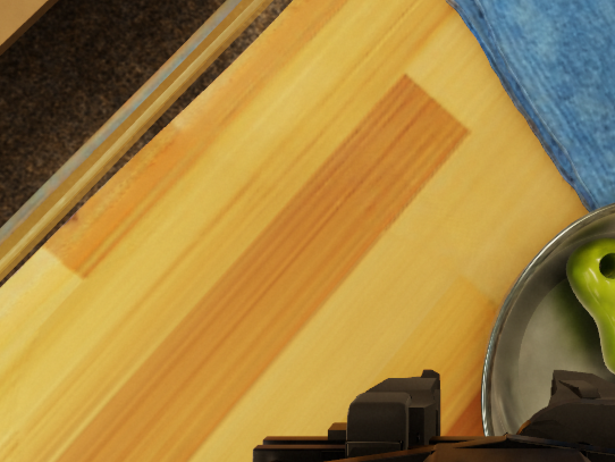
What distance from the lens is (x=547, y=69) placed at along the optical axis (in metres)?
0.225

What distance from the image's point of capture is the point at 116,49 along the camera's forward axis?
770mm

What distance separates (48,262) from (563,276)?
164mm

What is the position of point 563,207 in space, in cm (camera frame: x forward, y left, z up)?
(23.2, -9.0, 0.8)

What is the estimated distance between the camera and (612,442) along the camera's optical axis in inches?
4.80

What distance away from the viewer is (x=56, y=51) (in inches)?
30.34

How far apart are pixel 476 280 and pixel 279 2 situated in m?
0.604

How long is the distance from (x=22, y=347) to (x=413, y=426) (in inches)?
5.45

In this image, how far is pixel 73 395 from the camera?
23.3cm

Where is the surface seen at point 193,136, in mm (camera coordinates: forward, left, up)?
(235, 34, 30)

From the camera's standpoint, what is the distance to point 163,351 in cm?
23.3

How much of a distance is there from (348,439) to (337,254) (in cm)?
10.0

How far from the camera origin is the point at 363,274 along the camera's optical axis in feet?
0.764

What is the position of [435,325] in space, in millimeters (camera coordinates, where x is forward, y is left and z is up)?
(232, -43, -32)

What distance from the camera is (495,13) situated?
22.6 cm

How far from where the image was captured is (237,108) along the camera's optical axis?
0.235 m

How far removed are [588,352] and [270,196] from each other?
12.1cm
